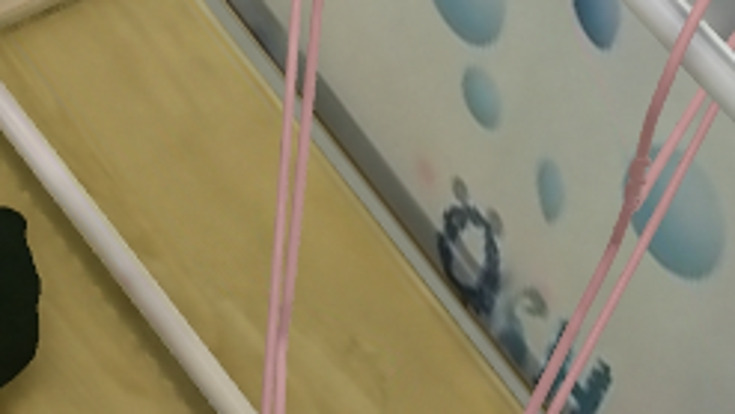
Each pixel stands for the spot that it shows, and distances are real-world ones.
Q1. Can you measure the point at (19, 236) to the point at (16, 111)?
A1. Looks like 0.07 m.

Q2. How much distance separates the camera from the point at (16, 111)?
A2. 1.29 m.

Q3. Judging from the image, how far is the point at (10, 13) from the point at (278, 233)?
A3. It's about 0.37 m.

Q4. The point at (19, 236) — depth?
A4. Close to 1.25 m.

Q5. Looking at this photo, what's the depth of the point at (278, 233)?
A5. The depth is 1.01 m.

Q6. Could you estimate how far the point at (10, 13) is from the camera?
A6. Maybe 1.33 m.

